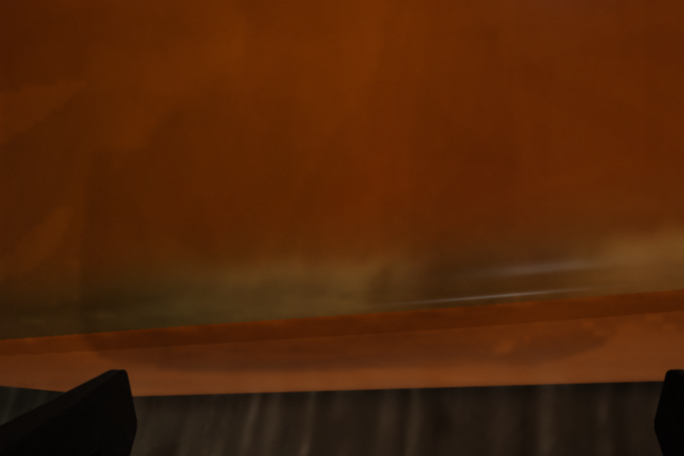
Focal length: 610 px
Question: Determine the axial distance between the fingertips and the orange box at (420, 364). Answer in cm. Format: JSON
Answer: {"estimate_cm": 7.5}

Question: If the jaws kept going straight ahead, would they pass within 2.6 cm of the orange box at (420, 364)? Format: JSON
Answer: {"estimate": false}

Question: Forward distance along the gripper's axis, fingertips to point (616, 451) in cm? Format: JSON
Answer: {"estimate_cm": 11.6}

Question: Camera distance of point (92, 115) in cm? Format: JSON
Answer: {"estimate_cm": 22.9}

Question: Sideways distance, fingertips to point (616, 451) in cm? Format: JSON Use signs: + is right.
Answer: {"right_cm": 10.6}

Question: Figure out the three-component gripper-frame offset to point (348, 158). Answer in cm. Format: JSON Count right and up and forward as positive.
Answer: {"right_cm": -1.1, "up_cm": 1.9, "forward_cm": 8.2}

